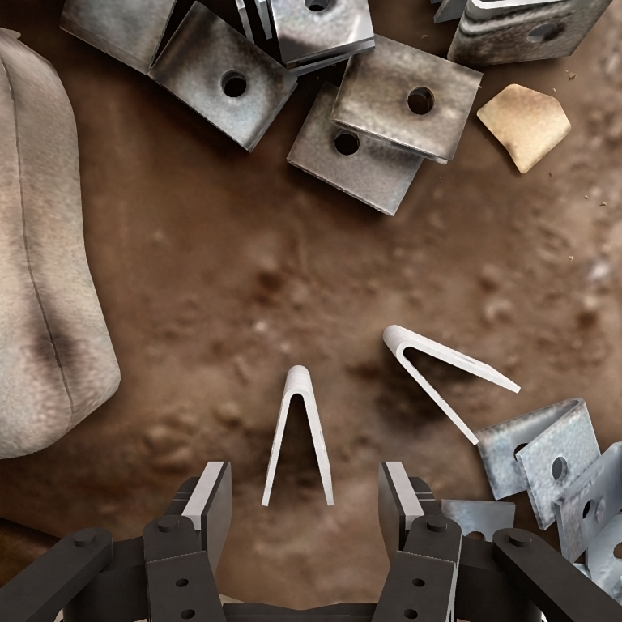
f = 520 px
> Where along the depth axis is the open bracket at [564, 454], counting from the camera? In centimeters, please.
~18.3 cm
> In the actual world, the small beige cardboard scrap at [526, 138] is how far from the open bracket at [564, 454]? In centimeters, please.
~11.3 cm
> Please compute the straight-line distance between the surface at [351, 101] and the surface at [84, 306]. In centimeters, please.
~11.3 cm
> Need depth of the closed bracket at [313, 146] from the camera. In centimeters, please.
~17.5 cm
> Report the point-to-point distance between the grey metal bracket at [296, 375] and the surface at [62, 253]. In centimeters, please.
~8.8 cm
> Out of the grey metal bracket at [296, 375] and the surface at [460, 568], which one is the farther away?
the grey metal bracket at [296, 375]
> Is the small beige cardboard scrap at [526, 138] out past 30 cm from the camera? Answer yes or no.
no
